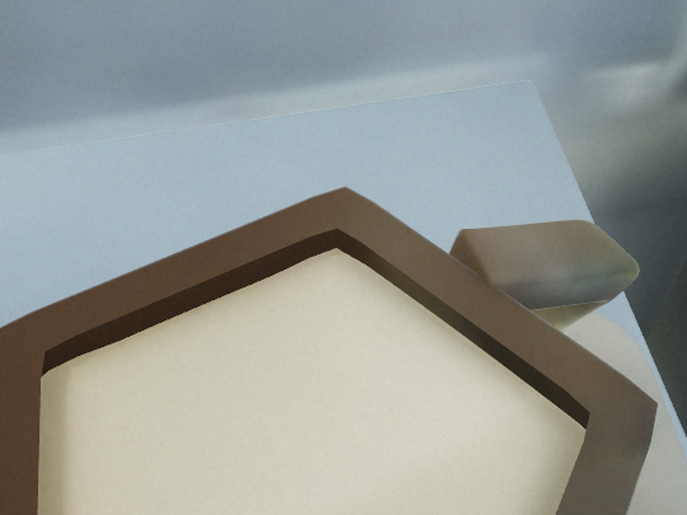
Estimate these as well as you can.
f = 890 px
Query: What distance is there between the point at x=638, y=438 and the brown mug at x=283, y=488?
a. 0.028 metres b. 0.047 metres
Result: b.
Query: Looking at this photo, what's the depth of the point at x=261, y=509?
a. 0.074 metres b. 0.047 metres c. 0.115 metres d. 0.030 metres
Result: c.
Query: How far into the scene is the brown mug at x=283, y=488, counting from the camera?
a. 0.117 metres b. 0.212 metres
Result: a.
